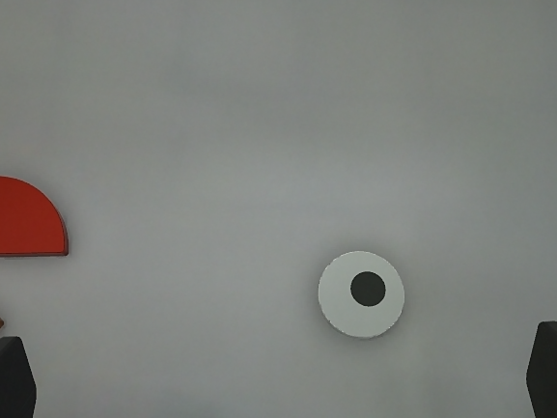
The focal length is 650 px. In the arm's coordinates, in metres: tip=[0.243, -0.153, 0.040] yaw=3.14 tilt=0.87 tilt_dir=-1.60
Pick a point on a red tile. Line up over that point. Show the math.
Red tile: at (10, 231)
Going straight down, the gripper lands at: (272, 378)
Offset right in the picture ≈ -0.076 m
Offset up in the picture ≈ 0.044 m
Picture right, in the arm's axes = (cos(yaw), sin(yaw)) = (cos(3.14), sin(3.14)) = (-1.000, 0.002)
Picture up, in the arm's axes = (-sin(yaw), cos(yaw)) = (-0.002, -1.000)
Move = offset right × picture right + offset up × picture up = -0.076 × (-1.000, 0.002) + 0.044 × (-0.002, -1.000) = (0.076, -0.044) m
Target = tip + move = (0.243, -0.153) + (0.076, -0.044) = (0.319, -0.197) m
Distance to move = √(0.076² + (-0.044)²) = 0.088 m
Lined up to begin with (within 0.02 m)? 0.088 ≥ 0.02, so no
